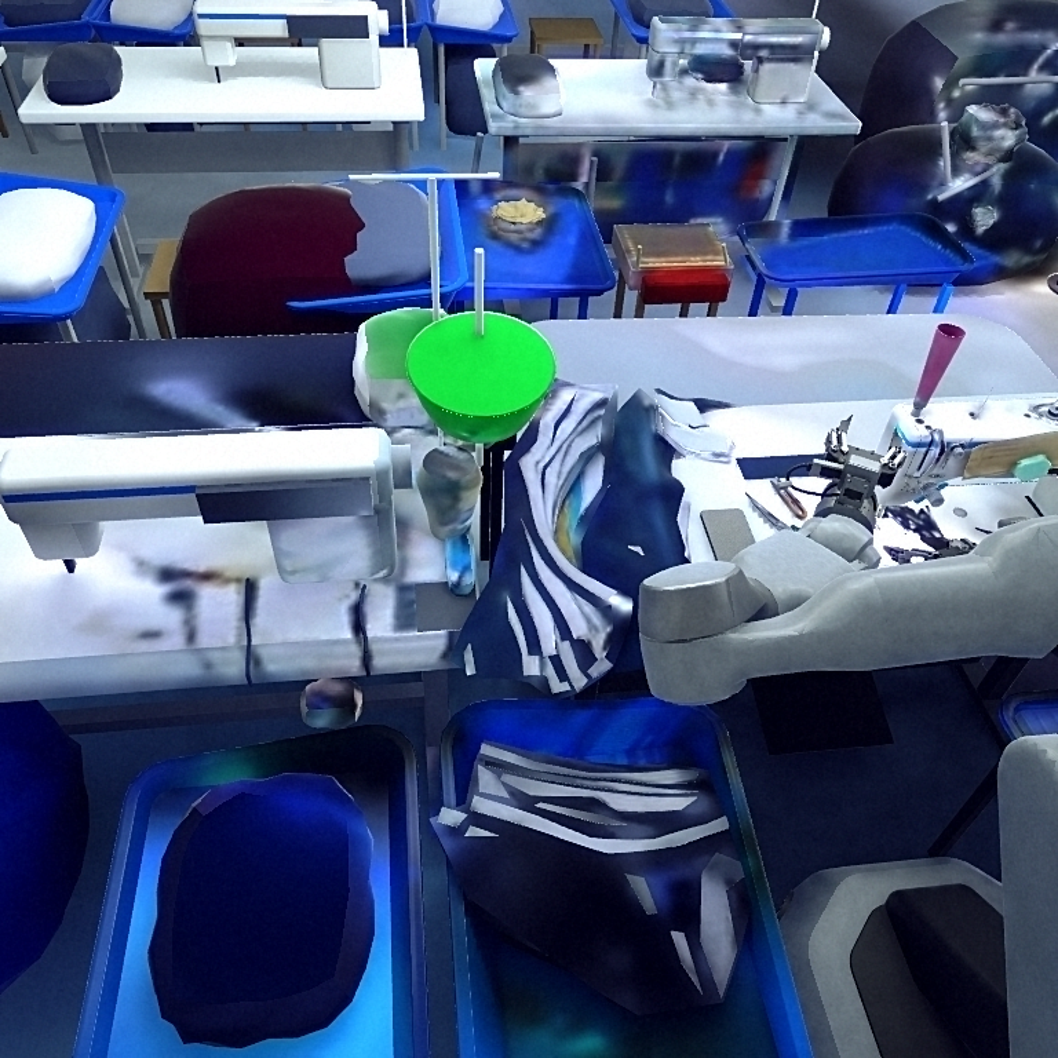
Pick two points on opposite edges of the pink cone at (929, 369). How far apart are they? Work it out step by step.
Physical size ≈ 12.0 cm
Edge pixels: (913, 399), (954, 325)
Size in pixels = sqrt((954 - 913)^2 + (399 - 325)^2) = 85 px
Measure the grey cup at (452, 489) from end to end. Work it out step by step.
Physical size ≈ 14.8 cm
Edge pixels: (439, 446), (465, 533)
Size in pixels = sqrt((465 - 439)^2 + (533 - 446)^2) = 91 px
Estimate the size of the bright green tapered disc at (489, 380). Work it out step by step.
Physical size ≈ 22.9 cm
Edge pixels: (421, 329), (534, 414)
Size in pixels = sqrt((534 - 421)^2 + (414 - 329)^2) = 141 px
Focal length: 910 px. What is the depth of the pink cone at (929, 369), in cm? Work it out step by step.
Distance = focal length * physical size / size in pixels = 910 * 12.0 / 85 = 128.5 cm
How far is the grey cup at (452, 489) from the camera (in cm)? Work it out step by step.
Distance = focal length * physical size / size in pixels = 910 * 14.8 / 91 = 148.0 cm
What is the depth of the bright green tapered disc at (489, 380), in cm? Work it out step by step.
Distance = focal length * physical size / size in pixels = 910 * 22.9 / 141 = 147.8 cm
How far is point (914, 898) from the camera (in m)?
1.426
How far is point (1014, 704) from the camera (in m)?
1.533
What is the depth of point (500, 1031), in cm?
115.8
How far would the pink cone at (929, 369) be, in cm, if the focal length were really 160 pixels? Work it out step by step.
Distance = focal length * physical size / size in pixels = 160 * 12.0 / 85 = 22.6 cm
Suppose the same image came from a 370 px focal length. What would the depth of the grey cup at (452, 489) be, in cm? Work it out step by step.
Distance = focal length * physical size / size in pixels = 370 * 14.8 / 91 = 60.2 cm
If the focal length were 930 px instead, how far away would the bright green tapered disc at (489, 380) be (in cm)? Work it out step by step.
Distance = focal length * physical size / size in pixels = 930 * 22.9 / 141 = 151.0 cm
